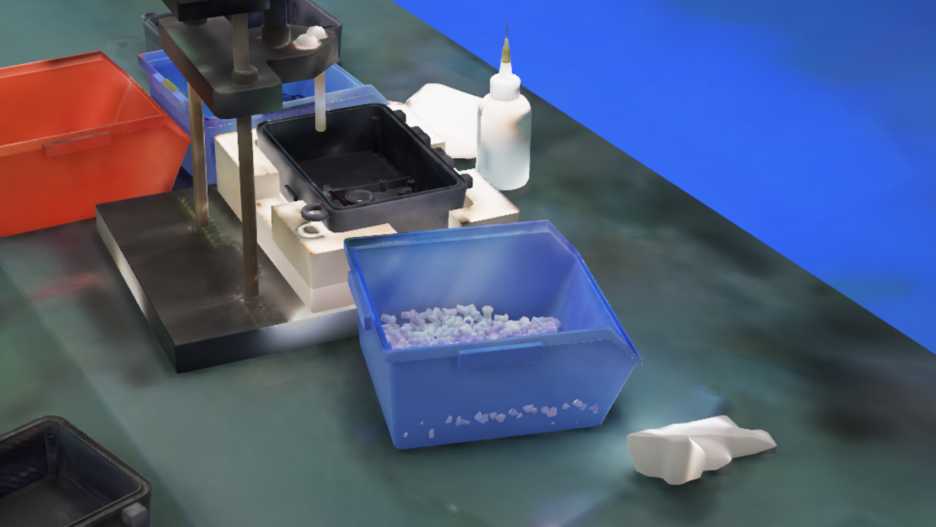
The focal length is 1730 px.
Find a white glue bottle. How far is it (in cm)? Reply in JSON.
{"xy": [506, 167], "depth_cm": 117.8}
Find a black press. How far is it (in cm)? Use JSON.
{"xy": [193, 256], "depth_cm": 105.9}
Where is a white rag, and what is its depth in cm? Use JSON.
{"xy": [718, 445], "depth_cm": 90.7}
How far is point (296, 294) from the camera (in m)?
1.02
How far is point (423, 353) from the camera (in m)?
0.88
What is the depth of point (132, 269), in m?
1.04
